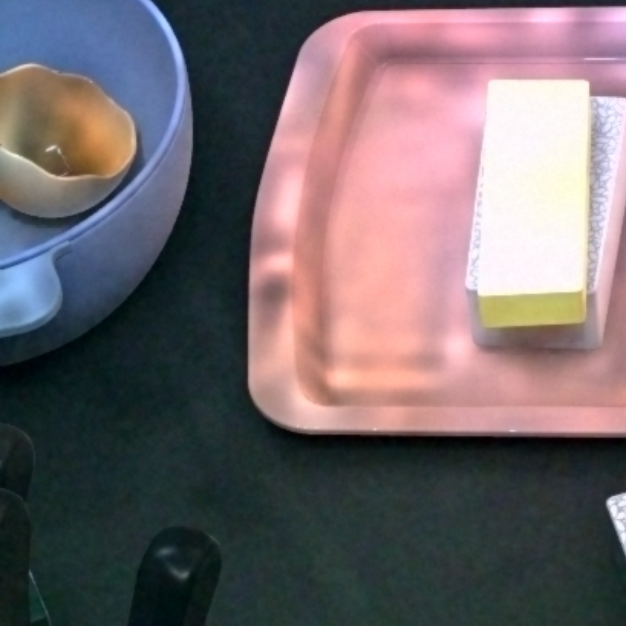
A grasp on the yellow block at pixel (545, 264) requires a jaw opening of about 3 cm.
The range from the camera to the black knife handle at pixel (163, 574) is 73 cm.
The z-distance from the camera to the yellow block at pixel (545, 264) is 96 cm.
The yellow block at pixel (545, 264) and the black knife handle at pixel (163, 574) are 25 cm apart.
